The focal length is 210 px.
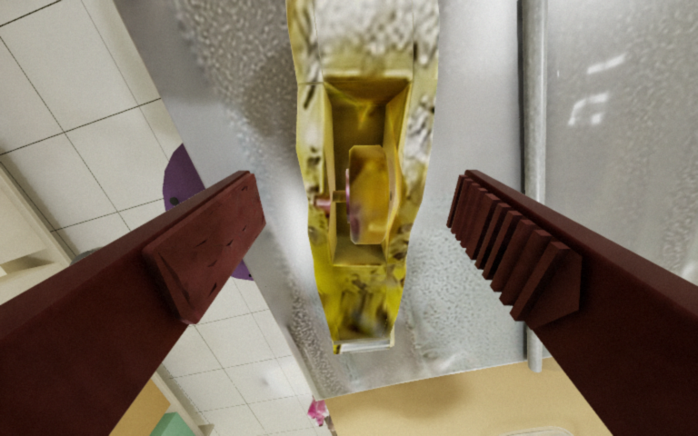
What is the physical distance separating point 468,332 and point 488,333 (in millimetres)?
18

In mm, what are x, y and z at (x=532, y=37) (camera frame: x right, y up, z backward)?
(93, 92, -107)

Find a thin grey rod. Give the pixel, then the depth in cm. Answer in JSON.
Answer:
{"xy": [532, 13], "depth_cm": 10.4}

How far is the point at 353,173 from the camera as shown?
0.283 feet

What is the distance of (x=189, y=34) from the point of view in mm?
117

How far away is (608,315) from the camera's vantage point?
32 millimetres

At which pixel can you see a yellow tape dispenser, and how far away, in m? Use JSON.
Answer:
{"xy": [387, 55], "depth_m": 0.068}

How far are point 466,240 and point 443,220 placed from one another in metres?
0.089

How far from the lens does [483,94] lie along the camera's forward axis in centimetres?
12.4

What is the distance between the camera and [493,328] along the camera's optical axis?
0.184 metres

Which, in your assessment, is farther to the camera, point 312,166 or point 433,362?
point 433,362

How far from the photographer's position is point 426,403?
0.222 meters

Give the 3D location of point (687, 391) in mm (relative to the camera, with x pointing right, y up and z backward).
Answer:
(39, -20, -24)

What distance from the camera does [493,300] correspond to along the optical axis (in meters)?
0.173

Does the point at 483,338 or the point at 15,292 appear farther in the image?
the point at 15,292

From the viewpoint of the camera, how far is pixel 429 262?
6.39 inches

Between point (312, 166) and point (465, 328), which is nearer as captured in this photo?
point (312, 166)

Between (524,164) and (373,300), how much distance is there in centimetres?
12.7

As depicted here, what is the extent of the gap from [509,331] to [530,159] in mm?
150
